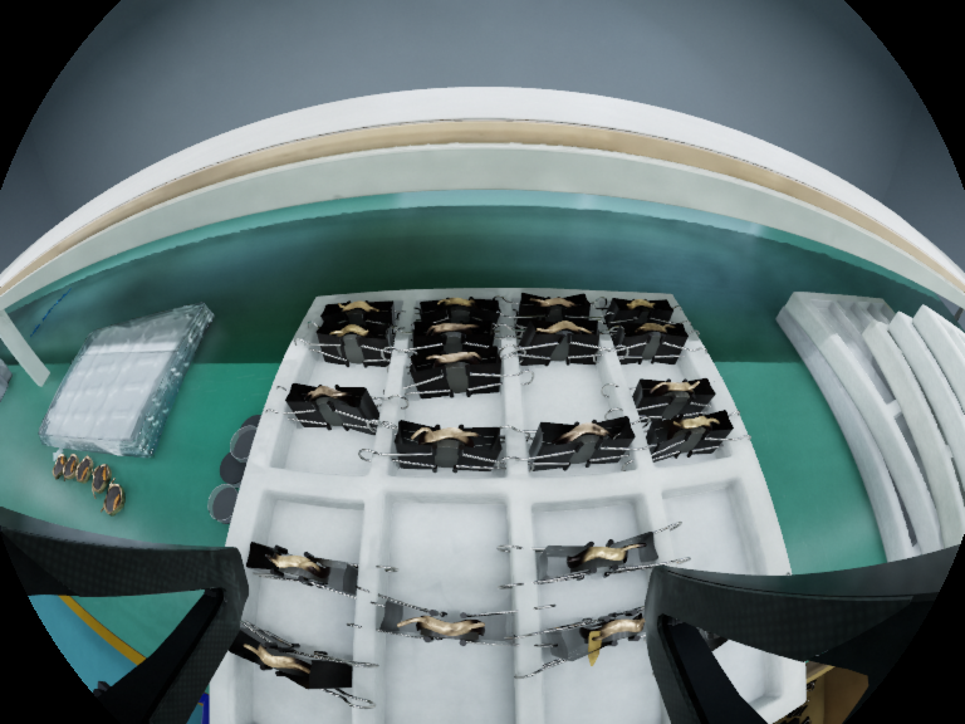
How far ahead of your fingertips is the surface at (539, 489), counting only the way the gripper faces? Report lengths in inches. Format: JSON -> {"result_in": 7.1}
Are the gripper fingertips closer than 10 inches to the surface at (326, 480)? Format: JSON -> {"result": true}
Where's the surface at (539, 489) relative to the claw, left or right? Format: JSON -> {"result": "right"}
